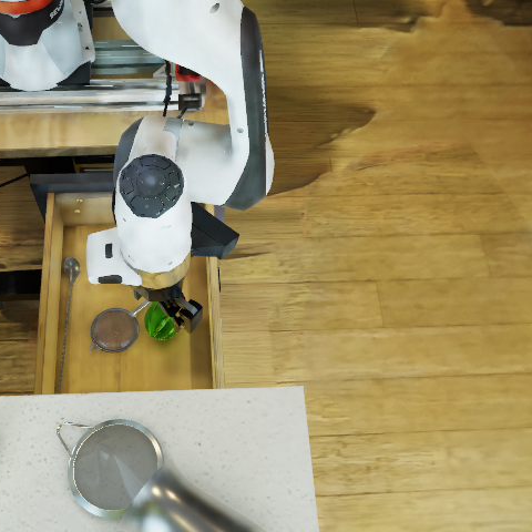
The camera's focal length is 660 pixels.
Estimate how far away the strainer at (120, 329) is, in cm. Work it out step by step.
Physical size: about 7.0 cm
Edge pixels: (115, 308), (126, 350)
Size in pixels = sqrt((126 - 115)^2 + (350 - 308)^2) = 43 px
Depth = focal length * physical size / size in pixels = 660 * 7.0 / 43 = 107.4 cm
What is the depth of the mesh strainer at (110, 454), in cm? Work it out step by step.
Physical size: about 9.4 cm
Edge pixels: (108, 420), (115, 517)
Size in pixels = sqrt((115 - 108)^2 + (517 - 420)^2) = 97 px
Depth = focal length * physical size / size in pixels = 660 * 9.4 / 97 = 64.0 cm
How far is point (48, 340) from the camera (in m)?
0.96
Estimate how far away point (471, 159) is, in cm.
197.4
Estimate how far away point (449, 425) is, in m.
1.61
